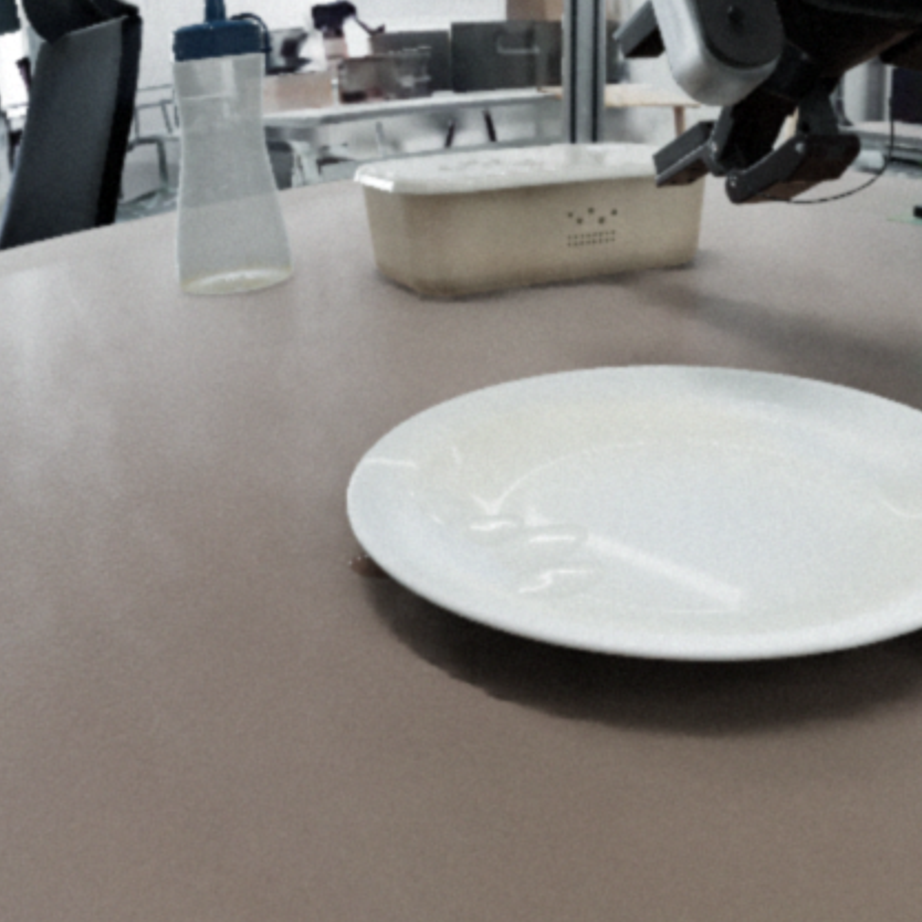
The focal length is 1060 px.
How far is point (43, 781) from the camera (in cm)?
19.9
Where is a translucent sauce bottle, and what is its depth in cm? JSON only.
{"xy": [239, 189], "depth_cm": 56.2}
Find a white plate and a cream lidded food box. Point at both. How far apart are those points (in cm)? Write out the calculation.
White plate: at (640, 485), depth ≈ 31.2 cm
Cream lidded food box: at (485, 253), depth ≈ 54.2 cm
Gap in the image plane ≈ 15.0 cm
Depth gap = 54.2 - 31.2 = 23.0 cm
Straight-line distance = √(gap in the image plane² + depth gap²) = √(15.0² + 23.0²) = 27.5 cm
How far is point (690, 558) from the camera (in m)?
0.27
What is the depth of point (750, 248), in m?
0.67
